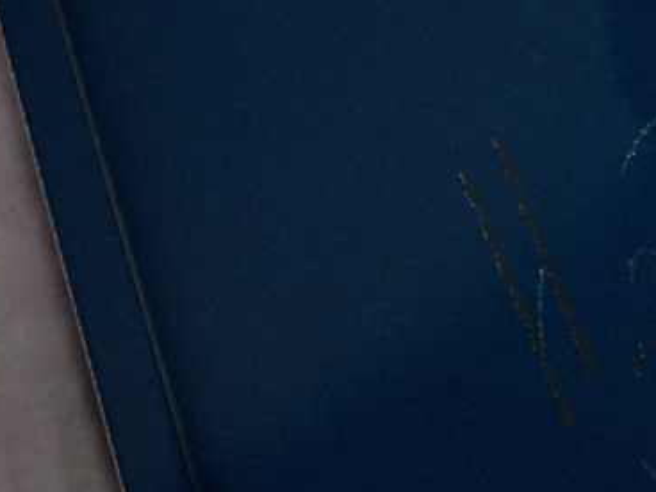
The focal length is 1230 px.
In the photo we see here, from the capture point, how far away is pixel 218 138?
0.674ft

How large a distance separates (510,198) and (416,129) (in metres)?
0.020

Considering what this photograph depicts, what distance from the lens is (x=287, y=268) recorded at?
196 millimetres

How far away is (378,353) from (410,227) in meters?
0.023

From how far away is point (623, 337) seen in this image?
0.636 ft

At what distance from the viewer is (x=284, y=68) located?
0.212 m

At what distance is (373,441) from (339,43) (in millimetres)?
71

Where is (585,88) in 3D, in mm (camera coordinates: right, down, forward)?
(45, -28, 214)

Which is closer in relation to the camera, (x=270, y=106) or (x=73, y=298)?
(x=73, y=298)

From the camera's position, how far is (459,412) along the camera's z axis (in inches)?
7.36

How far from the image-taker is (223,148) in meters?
0.205

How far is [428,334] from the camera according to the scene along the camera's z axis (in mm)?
192

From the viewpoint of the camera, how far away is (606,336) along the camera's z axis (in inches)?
7.63

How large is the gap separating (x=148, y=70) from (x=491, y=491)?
90 mm

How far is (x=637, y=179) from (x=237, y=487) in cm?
8.5

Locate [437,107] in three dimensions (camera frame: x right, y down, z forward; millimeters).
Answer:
(19, -24, 210)

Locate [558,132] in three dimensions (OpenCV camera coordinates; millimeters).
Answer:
(40, -19, 210)

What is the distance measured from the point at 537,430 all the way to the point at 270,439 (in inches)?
1.60

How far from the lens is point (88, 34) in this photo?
21.3 centimetres
